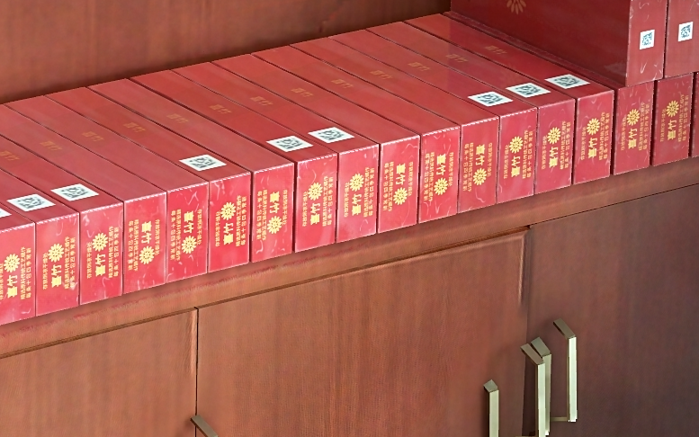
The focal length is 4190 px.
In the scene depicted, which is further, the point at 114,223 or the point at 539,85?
the point at 539,85

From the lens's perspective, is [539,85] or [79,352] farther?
[539,85]

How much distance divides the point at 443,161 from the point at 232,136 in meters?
0.206

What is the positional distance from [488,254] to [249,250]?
29.0 centimetres

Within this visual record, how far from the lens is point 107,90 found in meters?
4.076

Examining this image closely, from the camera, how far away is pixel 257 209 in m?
3.892

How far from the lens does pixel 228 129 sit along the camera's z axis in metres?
3.985

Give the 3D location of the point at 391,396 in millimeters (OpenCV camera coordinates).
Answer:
(41, 173, 4069)

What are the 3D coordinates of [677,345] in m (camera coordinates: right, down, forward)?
(0.336, 0.130, 4.296)

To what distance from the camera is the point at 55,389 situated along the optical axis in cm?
381.6

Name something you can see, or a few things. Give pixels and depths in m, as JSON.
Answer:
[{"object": "red carton", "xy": [357, 206], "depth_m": 3.961}]

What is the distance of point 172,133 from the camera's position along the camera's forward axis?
13.013 feet

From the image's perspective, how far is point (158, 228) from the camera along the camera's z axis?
3.827m

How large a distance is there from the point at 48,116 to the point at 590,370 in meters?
0.631

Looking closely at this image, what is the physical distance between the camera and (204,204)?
12.640ft

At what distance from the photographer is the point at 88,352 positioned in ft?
12.553

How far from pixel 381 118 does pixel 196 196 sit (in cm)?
25.9
